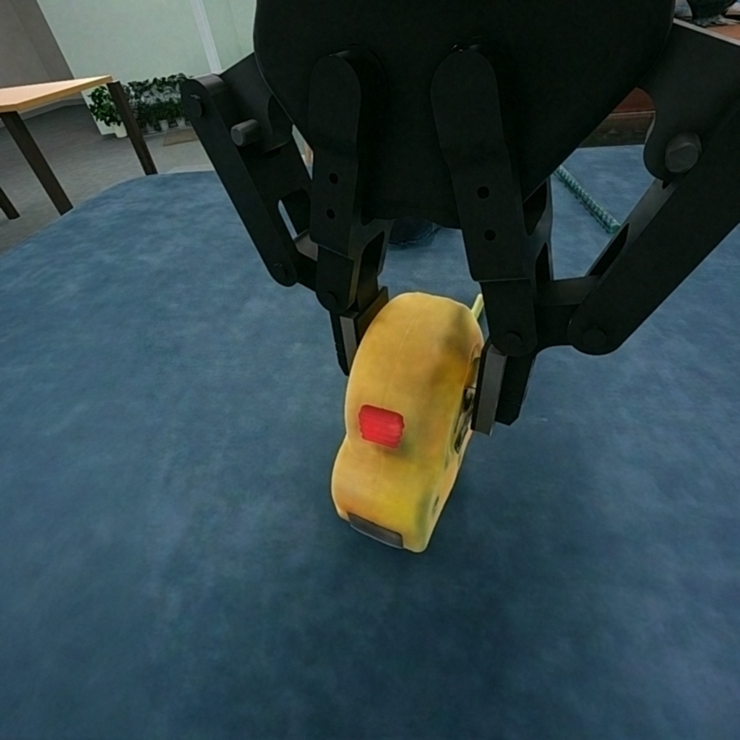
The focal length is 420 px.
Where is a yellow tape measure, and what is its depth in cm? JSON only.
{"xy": [439, 339], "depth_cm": 12.3}
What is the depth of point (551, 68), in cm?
7.2
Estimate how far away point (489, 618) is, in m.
0.148
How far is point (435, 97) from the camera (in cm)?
7.6
